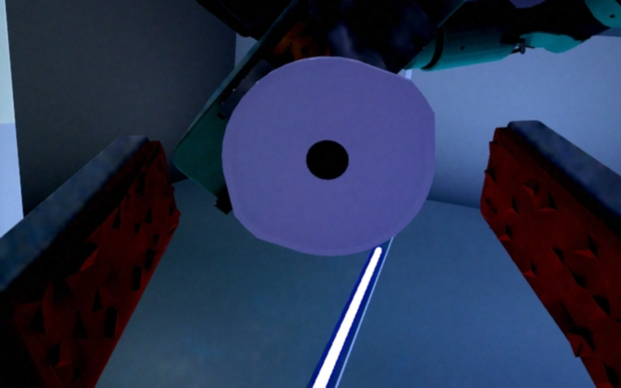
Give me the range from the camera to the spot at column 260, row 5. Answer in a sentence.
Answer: Along the camera's viewing axis, the spot at column 260, row 5 is 13.5 cm out.
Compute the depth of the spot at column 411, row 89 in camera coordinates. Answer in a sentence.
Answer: In camera coordinates, the spot at column 411, row 89 has a depth of 7.1 cm.
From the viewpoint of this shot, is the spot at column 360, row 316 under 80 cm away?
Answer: no
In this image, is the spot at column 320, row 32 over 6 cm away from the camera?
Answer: yes
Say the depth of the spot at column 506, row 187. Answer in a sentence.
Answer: The distance from the camera to the spot at column 506, row 187 is 6.4 cm.
